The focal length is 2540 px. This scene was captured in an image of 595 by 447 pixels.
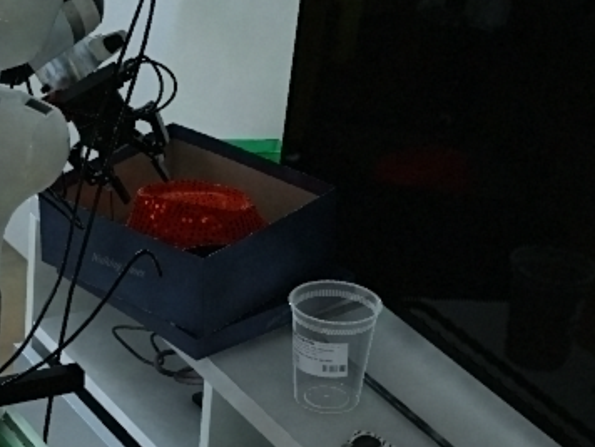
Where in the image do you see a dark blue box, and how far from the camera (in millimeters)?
(253, 328), 3330 millimeters

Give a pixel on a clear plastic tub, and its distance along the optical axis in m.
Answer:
[338,323], 3.110 m

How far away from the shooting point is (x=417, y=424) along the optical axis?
124.63 inches

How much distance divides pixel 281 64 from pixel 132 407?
0.645 meters

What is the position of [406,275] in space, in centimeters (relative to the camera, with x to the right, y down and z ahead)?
(14.3, 6.8, 332.8)

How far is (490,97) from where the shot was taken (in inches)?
122.83

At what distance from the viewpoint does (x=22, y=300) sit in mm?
4651

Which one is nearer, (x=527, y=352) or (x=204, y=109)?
(x=527, y=352)

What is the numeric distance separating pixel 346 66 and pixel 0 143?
0.874 metres

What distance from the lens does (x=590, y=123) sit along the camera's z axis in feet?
9.710

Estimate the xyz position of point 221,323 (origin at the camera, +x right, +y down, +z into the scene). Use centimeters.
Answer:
(-9.9, 13.0, 329.4)

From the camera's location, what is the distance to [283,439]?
3.148 metres

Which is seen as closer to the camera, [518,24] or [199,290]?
[518,24]

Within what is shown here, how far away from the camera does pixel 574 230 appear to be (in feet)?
9.885

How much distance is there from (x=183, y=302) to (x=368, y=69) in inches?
15.49

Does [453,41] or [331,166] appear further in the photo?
[331,166]

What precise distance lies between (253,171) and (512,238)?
1.659 ft

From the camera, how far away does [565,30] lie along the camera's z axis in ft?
9.765

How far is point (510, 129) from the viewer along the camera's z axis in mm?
3094
